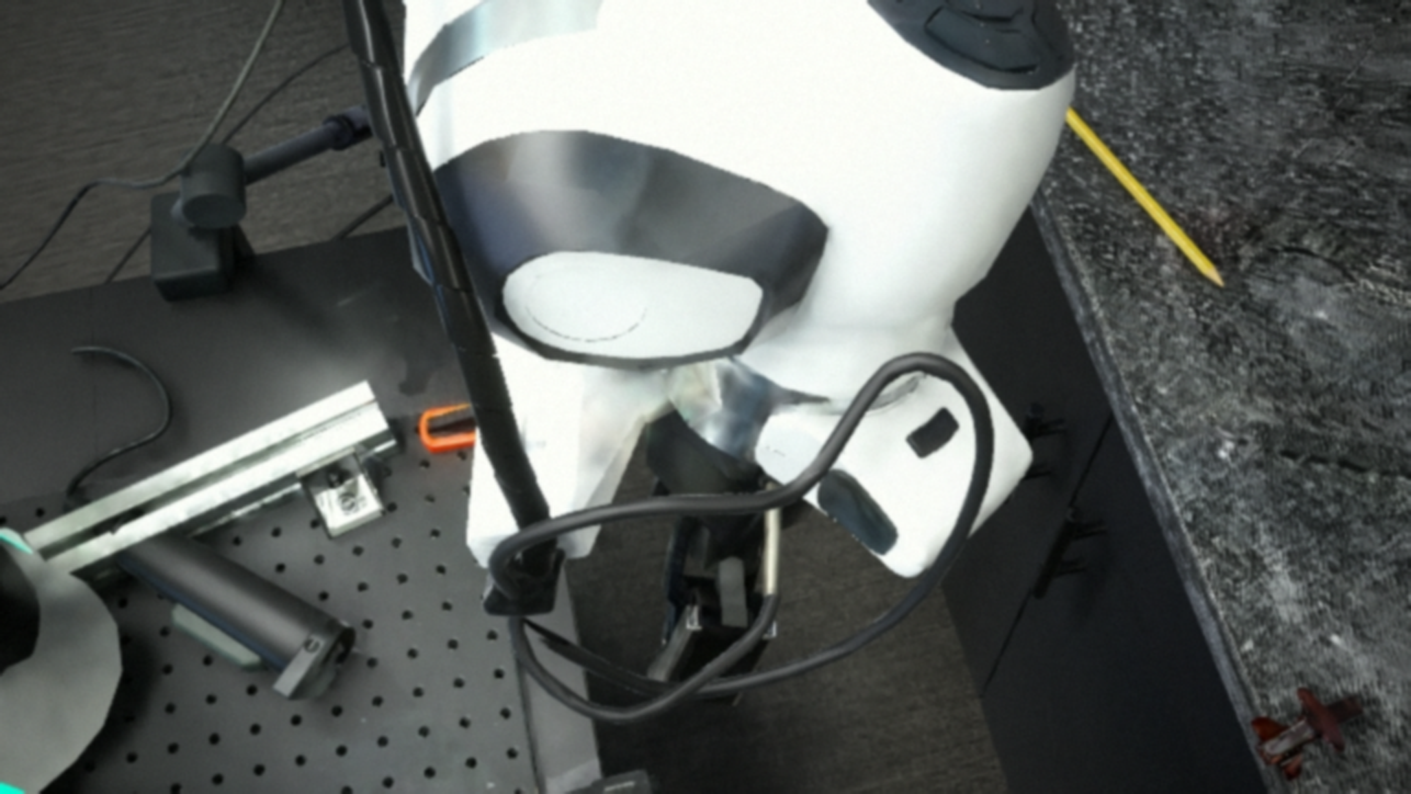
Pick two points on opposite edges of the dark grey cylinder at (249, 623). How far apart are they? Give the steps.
Physical size ≈ 15.8 cm
Endpoints: (122, 553), (337, 672)
Apparent size = √((337 − 122)² + (672 − 553)²) = 246 px
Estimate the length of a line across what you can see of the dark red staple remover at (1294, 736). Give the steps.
Physical size ≈ 5.9 cm
Endpoints: (1261, 759), (1353, 697)
Apparent size = √((1353 − 1261)² + (759 − 697)²) = 111 px
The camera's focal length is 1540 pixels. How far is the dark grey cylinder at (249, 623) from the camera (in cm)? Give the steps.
Depth = focal length × physical size ÷ apparent size = 1540 × 15.8 ÷ 246 = 98.9 cm
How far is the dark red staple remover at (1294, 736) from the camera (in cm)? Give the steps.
Depth = focal length × physical size ÷ apparent size = 1540 × 5.9 ÷ 111 = 81.9 cm
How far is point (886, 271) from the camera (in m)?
0.421
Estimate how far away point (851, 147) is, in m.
0.390
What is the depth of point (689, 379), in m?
0.497
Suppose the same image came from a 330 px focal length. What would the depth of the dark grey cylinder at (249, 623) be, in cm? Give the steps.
Depth = focal length × physical size ÷ apparent size = 330 × 15.8 ÷ 246 = 21.2 cm
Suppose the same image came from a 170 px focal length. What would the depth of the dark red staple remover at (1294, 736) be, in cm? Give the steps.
Depth = focal length × physical size ÷ apparent size = 170 × 5.9 ÷ 111 = 9.0 cm
